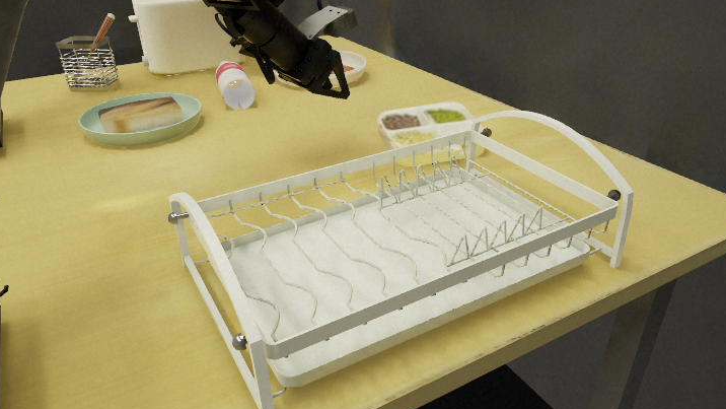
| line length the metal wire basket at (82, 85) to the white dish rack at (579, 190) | 1.054 m |
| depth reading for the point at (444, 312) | 0.508 m |
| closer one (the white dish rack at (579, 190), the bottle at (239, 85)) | the white dish rack |
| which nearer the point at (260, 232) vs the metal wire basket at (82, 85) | the point at (260, 232) |
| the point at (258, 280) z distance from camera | 0.554 m |
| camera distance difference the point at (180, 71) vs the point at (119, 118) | 0.307 m |
